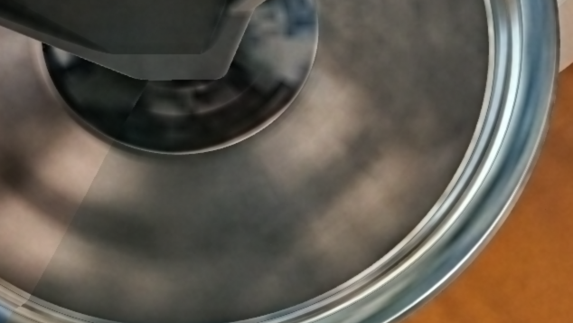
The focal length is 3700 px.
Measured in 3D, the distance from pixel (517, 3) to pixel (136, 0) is 5.9 centimetres.
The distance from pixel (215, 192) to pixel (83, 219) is 1.7 centimetres.
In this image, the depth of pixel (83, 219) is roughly 47.3 centimetres.
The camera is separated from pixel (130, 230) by 47.2 centimetres.
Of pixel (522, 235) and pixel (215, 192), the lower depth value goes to pixel (215, 192).
